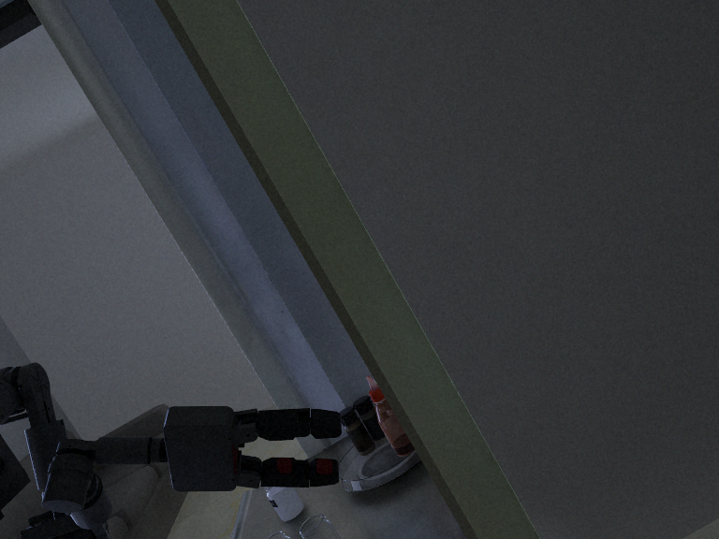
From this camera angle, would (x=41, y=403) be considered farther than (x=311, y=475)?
Yes

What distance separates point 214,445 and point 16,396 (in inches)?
18.34

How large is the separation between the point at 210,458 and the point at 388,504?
32.5 cm

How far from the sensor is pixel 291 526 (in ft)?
4.279

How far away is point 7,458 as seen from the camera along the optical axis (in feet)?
3.597

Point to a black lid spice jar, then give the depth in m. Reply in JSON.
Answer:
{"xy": [359, 441], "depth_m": 1.374}

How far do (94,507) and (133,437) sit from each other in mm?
165

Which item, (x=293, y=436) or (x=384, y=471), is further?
(x=384, y=471)

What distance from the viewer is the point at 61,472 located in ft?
3.598

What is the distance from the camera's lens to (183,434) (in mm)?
1112

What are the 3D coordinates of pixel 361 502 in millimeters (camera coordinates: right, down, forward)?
(4, 438, 1238)

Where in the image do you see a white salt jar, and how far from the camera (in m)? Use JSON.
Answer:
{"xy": [285, 502], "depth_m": 1.326}

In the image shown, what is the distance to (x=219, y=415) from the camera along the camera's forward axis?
3.683ft

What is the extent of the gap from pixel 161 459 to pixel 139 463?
0.124ft

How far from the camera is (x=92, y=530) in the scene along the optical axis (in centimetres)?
127.5

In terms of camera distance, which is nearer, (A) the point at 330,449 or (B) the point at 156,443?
(B) the point at 156,443

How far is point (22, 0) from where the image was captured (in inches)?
57.63

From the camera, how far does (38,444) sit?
1.303m

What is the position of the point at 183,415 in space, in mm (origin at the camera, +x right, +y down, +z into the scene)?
(-299, 247, 1118)
